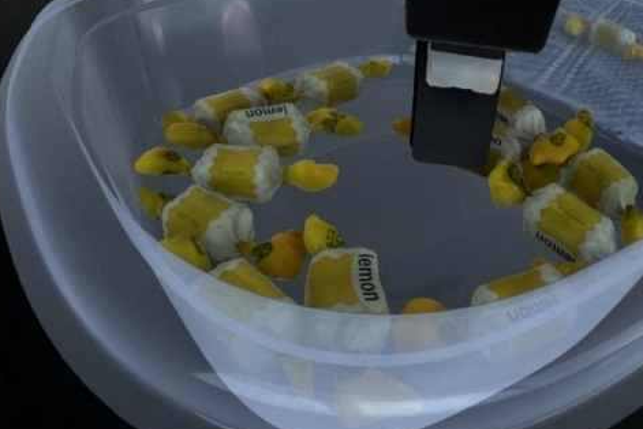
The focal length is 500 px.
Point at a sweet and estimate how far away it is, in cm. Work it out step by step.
Location: (279, 120)
Edge pixels: (179, 145), (358, 120)
Size in the image = √((358 - 179)² + (145 - 120)²) = 181 px
Actual size ≈ 5.8 cm
Depth = focal length × actual size / size in the image = 500 × 5.8 / 181 = 16.0 cm
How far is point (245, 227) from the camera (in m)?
0.115
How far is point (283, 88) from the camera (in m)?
0.161
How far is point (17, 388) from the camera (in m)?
0.090
